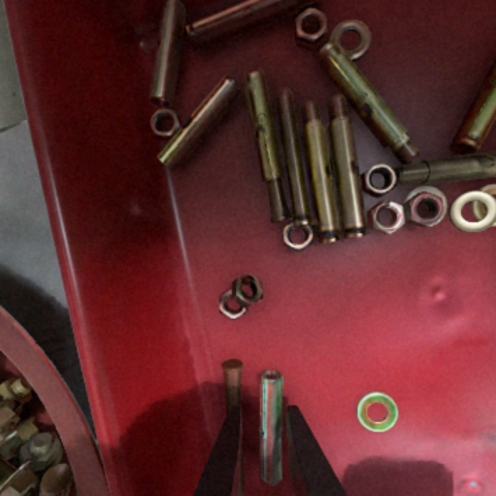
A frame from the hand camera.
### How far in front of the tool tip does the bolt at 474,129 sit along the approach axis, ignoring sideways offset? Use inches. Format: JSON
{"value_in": 1.5}

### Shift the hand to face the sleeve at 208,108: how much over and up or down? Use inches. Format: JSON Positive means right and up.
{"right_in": -0.8, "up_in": 4.3}

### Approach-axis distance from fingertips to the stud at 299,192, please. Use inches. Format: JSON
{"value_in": 1.4}

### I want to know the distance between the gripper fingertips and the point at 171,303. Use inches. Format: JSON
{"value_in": 2.2}

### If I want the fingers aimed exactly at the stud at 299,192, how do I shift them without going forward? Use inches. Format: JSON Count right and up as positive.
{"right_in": 0.6, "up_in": 3.1}

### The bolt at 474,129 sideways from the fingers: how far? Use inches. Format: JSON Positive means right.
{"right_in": 3.0}

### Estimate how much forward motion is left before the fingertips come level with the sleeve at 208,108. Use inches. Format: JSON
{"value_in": 2.0}

